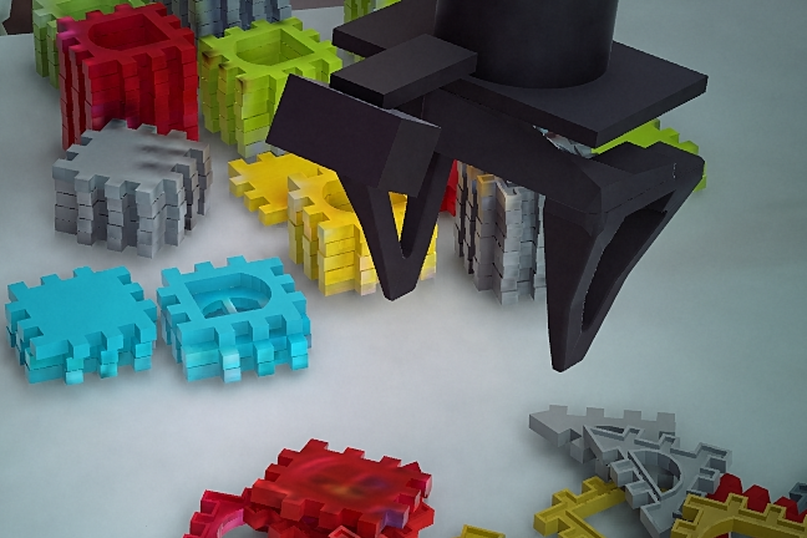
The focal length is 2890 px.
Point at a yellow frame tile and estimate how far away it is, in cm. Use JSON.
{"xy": [721, 521], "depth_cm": 95.6}
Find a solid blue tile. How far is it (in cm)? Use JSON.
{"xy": [105, 309], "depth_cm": 108.2}
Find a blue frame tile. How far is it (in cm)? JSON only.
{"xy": [278, 287], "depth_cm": 109.6}
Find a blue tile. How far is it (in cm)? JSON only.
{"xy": [264, 366], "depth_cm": 107.4}
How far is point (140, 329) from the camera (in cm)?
107.0
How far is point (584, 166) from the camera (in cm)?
89.0
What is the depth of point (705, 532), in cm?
95.2
